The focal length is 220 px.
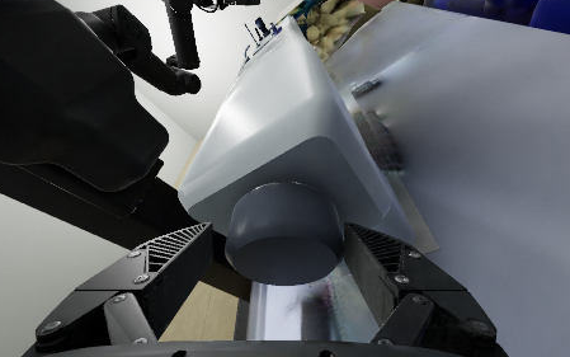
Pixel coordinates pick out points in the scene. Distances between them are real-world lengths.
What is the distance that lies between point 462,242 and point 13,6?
2.276ft

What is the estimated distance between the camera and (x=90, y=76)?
390mm

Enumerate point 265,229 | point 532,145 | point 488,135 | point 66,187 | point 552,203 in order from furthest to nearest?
1. point 66,187
2. point 488,135
3. point 532,145
4. point 552,203
5. point 265,229

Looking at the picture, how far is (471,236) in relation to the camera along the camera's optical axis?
24.3 centimetres

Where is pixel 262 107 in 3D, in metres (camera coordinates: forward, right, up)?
(0.174, -0.018, 0.057)

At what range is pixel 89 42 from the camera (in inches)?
16.28

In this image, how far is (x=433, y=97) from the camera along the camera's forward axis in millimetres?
404

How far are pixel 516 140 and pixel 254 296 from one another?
1.421ft

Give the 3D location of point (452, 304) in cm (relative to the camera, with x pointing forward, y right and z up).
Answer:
(6.9, 5.2, -3.9)

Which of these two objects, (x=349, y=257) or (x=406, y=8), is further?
(x=406, y=8)

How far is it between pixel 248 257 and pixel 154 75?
742 millimetres

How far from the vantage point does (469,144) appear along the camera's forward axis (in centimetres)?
30.9

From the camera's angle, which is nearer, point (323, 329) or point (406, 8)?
point (323, 329)

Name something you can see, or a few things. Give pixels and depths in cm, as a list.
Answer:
- sewing machine hand wheel [281,242]: 11.9 cm

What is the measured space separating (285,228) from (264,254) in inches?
1.00

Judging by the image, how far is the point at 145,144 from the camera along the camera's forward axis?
463mm

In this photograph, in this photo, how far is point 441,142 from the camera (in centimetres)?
33.6

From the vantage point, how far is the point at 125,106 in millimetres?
451
